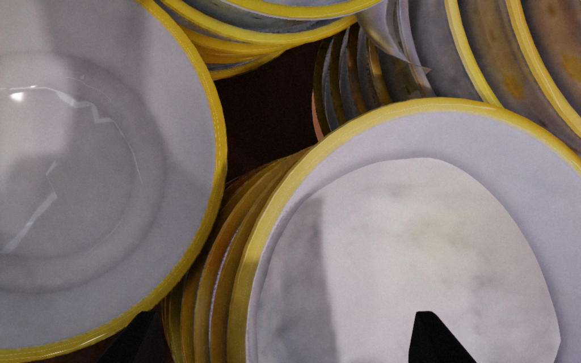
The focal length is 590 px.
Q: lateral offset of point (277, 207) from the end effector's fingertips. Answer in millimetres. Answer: It comes to 2 millimetres left.
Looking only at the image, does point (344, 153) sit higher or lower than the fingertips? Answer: In the image, point (344, 153) appears higher than the fingertips.
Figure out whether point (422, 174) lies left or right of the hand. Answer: Point (422, 174)? right.
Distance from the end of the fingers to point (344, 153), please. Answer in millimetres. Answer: 57 millimetres away.
